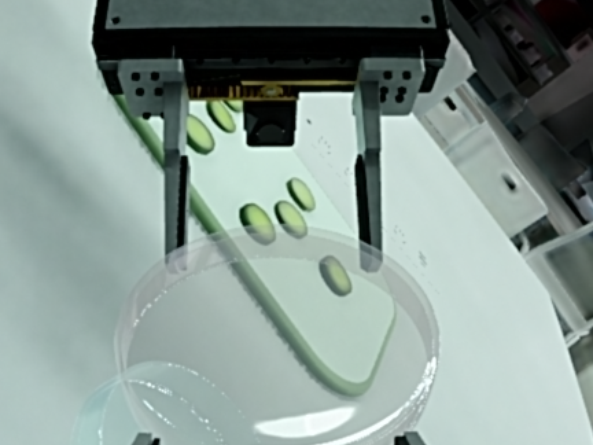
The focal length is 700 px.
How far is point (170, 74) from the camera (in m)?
0.285
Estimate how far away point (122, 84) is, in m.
0.290
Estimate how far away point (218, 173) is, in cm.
45.8
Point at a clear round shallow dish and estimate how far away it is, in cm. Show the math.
Pixel: (261, 317)
Endpoints: (115, 357), (438, 357)
Apparent size = 438 - 115 = 323 px
Actual size ≈ 10.0 cm
Depth = focal length * actual size / apparent size = 700 * 10.0 / 323 = 21.7 cm
